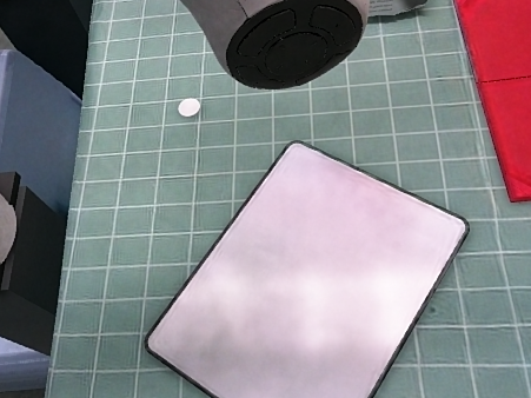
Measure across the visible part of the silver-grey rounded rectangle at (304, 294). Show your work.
Real size: about 22.7 cm
Edges: (214, 242), (400, 350)
Size in pixels = sqrt((400 - 214)^2 + (350 - 242)^2) = 215 px
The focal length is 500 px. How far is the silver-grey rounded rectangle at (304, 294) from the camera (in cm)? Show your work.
Distance from the camera = focal length * real size / size in pixels = 500 * 22.7 / 215 = 52.8 cm
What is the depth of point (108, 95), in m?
0.68
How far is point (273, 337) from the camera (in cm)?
51.1
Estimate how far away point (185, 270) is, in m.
0.56
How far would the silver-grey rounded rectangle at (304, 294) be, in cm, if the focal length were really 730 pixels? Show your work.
Distance from the camera = focal length * real size / size in pixels = 730 * 22.7 / 215 = 77.1 cm
